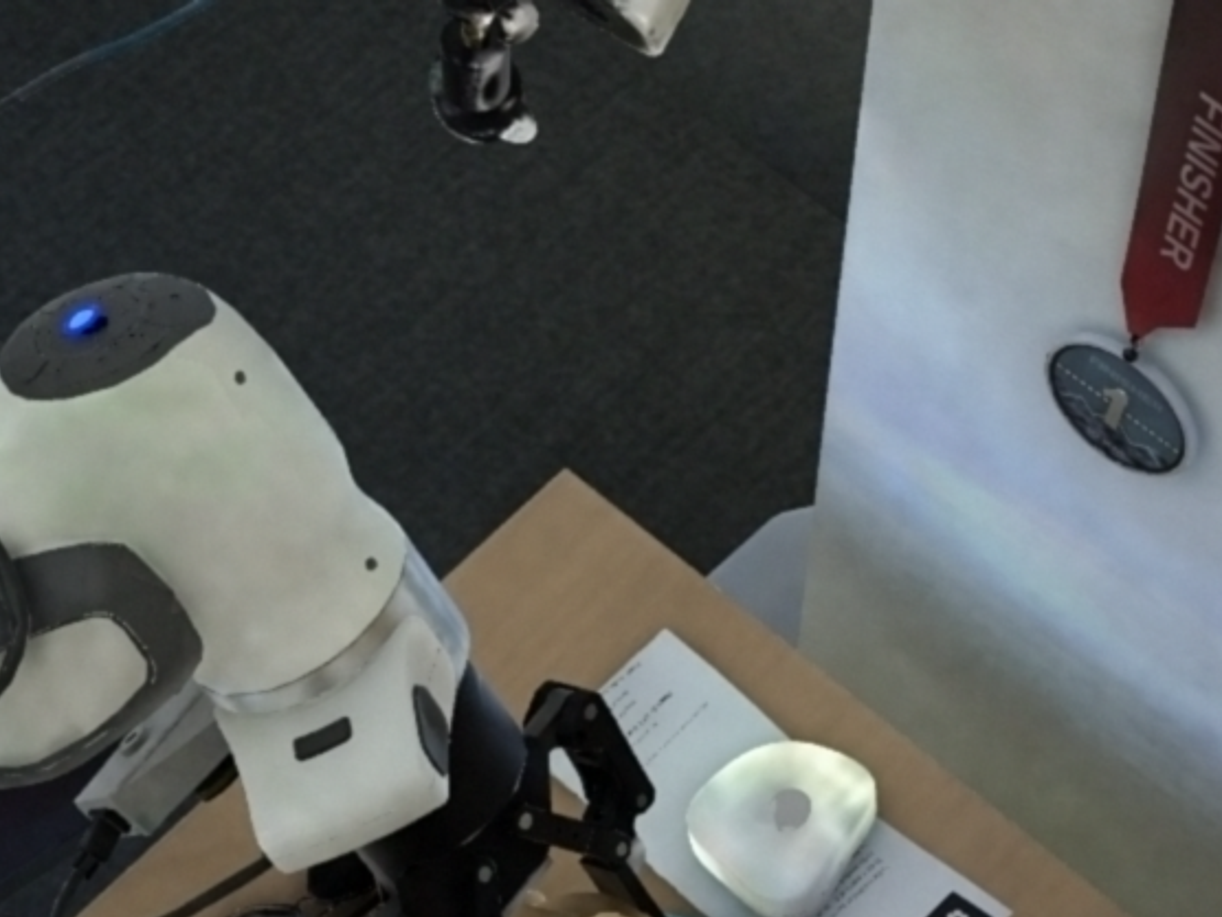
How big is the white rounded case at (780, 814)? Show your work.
Actual size ~ 7.8 cm
Endpoints: (735, 892), (819, 747)
Apparent size = sqrt((819 - 735)**2 + (892 - 747)**2) = 168 px
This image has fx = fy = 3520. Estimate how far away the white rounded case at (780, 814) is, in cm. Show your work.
Depth = focal length * actual size / apparent size = 3520 * 7.8 / 168 = 163.4 cm
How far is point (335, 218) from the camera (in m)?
2.703
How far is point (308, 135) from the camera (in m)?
2.740
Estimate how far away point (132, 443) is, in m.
1.114
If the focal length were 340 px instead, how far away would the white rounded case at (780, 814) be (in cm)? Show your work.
Depth = focal length * actual size / apparent size = 340 * 7.8 / 168 = 15.8 cm
